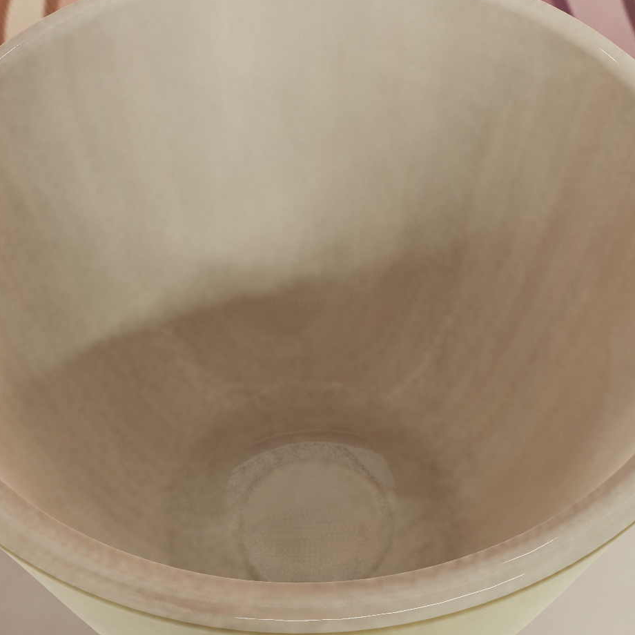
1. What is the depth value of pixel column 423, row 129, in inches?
approximately 4.3 in
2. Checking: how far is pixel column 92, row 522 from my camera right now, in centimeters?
approximately 11.2 cm
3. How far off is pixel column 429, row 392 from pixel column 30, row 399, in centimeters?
approximately 7.9 cm
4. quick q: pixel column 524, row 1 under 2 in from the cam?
no
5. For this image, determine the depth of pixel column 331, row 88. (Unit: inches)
approximately 4.3 in
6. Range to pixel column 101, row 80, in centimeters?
approximately 9.4 cm
